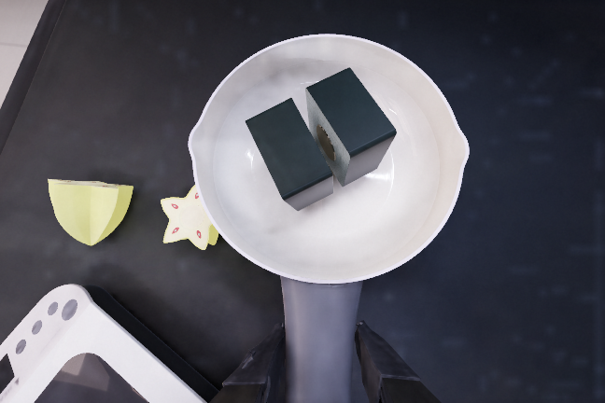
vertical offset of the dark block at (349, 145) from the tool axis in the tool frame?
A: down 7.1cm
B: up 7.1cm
B
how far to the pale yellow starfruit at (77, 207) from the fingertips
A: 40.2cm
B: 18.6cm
B
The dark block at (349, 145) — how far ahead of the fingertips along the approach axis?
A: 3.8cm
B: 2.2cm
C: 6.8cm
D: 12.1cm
B
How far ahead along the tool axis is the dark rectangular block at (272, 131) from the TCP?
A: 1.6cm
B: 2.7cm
B
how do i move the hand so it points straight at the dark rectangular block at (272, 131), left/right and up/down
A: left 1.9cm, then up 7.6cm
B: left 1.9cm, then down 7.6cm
A
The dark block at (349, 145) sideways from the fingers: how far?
right 1.1cm
